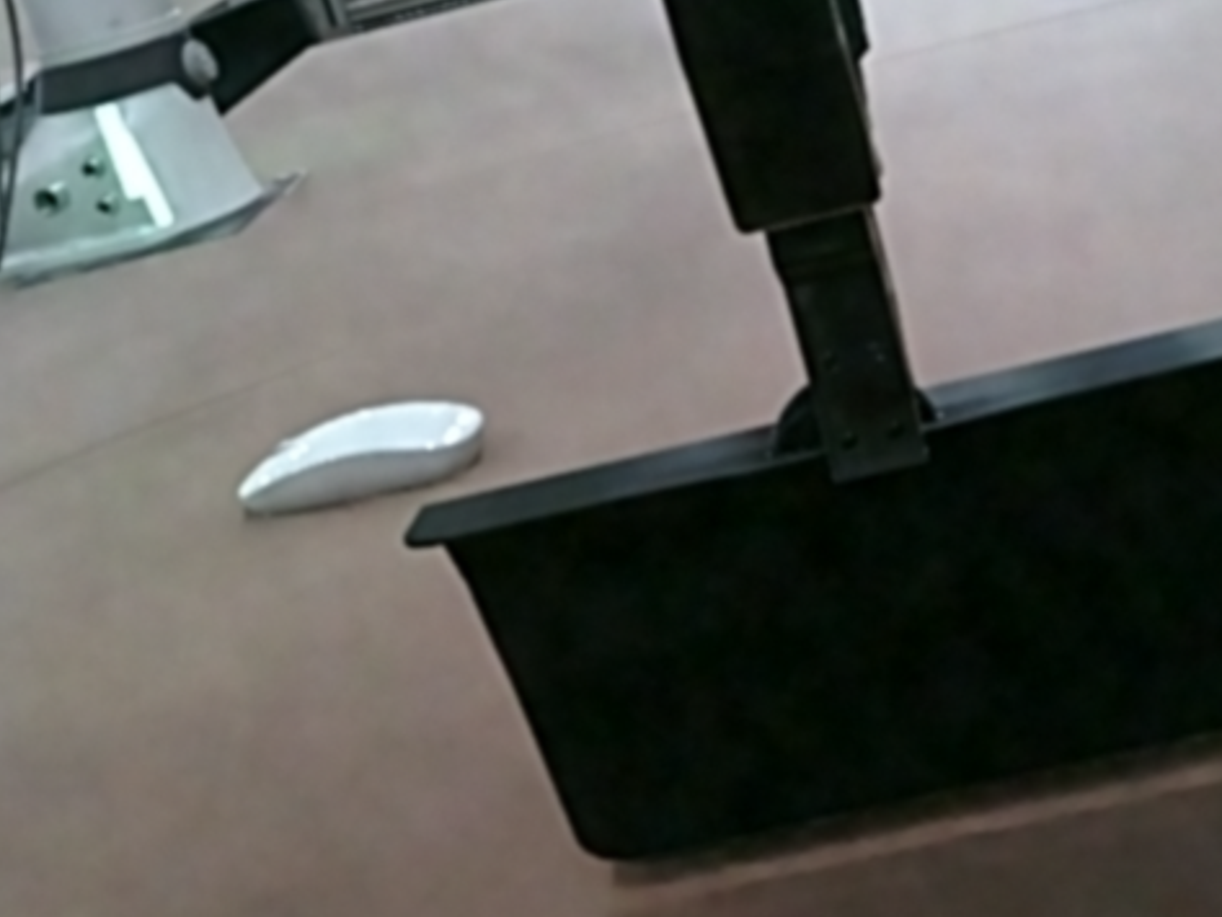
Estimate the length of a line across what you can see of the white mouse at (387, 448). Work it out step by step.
True size: about 10.7 cm
Opposite edges: (251, 477), (482, 428)
Size in pixels = sqrt((482 - 251)^2 + (477 - 428)^2) = 236 px
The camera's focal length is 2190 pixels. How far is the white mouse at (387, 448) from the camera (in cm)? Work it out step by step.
Distance from the camera = focal length * true size / size in pixels = 2190 * 10.7 / 236 = 99.3 cm
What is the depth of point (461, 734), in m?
0.709
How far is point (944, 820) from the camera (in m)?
0.581
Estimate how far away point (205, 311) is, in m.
1.417
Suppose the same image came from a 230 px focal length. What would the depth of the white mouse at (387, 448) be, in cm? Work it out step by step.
Distance from the camera = focal length * true size / size in pixels = 230 * 10.7 / 236 = 10.4 cm
